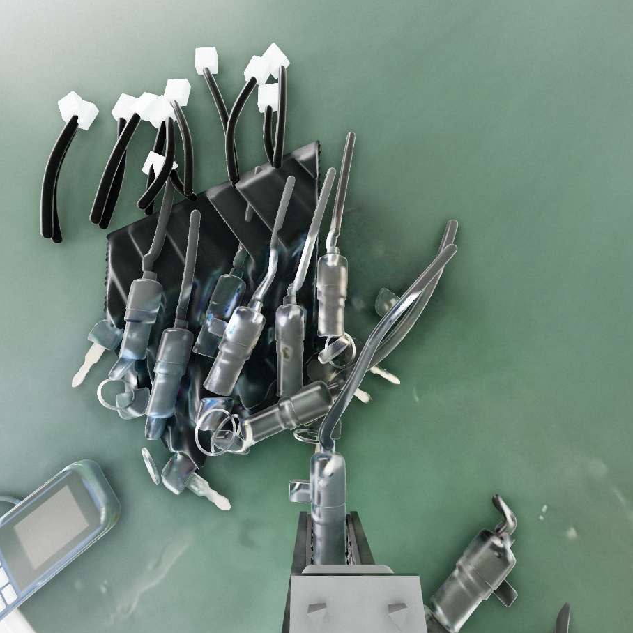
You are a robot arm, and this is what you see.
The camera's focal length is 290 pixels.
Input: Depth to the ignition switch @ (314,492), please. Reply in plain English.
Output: Around 15.8 centimetres.
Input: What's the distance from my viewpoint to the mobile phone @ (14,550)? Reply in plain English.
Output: The camera is 18.4 centimetres from the mobile phone @ (14,550).
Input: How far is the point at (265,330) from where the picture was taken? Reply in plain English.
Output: 20.2 centimetres, roughly.
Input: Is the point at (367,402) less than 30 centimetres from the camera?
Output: yes
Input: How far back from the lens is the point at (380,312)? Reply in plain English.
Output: That's 21.4 centimetres.
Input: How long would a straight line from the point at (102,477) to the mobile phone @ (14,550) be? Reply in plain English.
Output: ~5.7 centimetres
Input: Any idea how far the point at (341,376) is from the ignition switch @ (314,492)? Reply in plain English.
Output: My estimate is 6.5 centimetres.
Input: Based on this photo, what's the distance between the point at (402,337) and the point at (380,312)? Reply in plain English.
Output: roughly 2.3 centimetres
